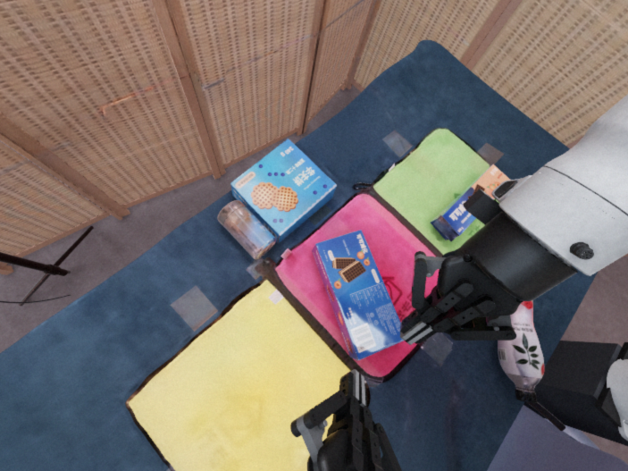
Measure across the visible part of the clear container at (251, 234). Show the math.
Real span ≈ 10.3 cm
Edges: (231, 213), (267, 251)
Span in the image = √((267 - 231)² + (251 - 213)²) = 52 px
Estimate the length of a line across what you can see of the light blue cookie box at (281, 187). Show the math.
Real span ≈ 15.4 cm
Edges: (259, 161), (308, 218)
Span in the image = √((308 - 259)² + (218 - 161)²) = 75 px
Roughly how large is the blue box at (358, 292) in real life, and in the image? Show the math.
Real span ≈ 21.2 cm
Edges: (338, 236), (379, 351)
Span in the image = √((379 - 338)² + (351 - 236)²) = 122 px
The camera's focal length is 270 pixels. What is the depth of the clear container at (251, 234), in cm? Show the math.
Distance = focal length × real span / span in the image = 270 × 10.3 / 52 = 53.5 cm
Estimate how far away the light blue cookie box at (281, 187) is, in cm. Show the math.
Distance = focal length × real span / span in the image = 270 × 15.4 / 75 = 55.4 cm
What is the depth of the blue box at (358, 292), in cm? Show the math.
Distance = focal length × real span / span in the image = 270 × 21.2 / 122 = 46.9 cm
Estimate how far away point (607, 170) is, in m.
0.19
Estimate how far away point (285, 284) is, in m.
0.54
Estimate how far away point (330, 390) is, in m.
0.48
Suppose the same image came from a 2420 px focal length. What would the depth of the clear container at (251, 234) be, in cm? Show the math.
Distance = focal length × real span / span in the image = 2420 × 10.3 / 52 = 479.3 cm
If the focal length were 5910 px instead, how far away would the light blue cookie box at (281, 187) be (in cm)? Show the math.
Distance = focal length × real span / span in the image = 5910 × 15.4 / 75 = 1213.5 cm
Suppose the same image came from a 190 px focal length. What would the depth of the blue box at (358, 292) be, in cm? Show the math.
Distance = focal length × real span / span in the image = 190 × 21.2 / 122 = 33.0 cm
